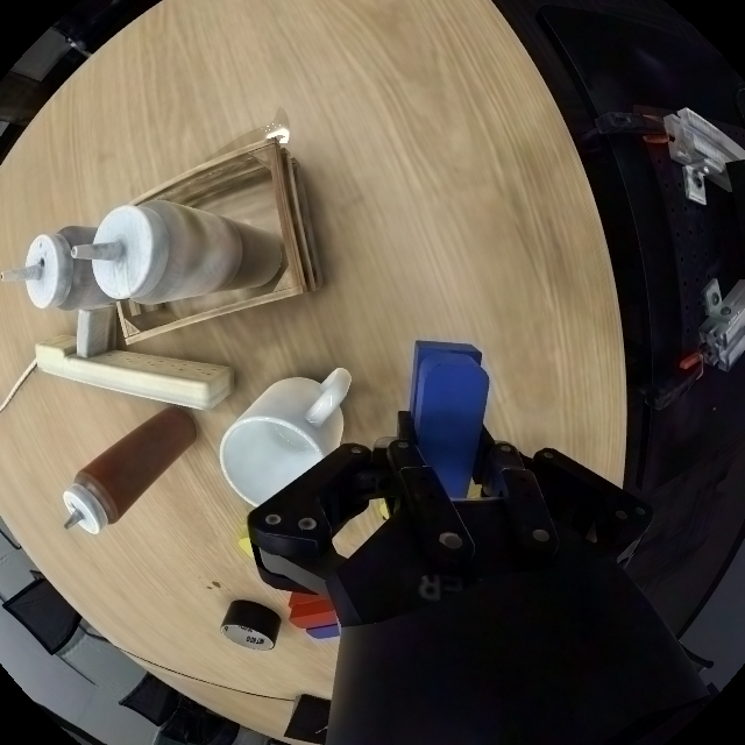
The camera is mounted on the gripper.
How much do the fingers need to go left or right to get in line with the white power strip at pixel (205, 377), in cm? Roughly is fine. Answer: Best guess: 17 cm left.
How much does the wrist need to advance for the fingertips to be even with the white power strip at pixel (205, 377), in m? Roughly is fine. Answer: Roughly 0.06 m ahead of the tips.
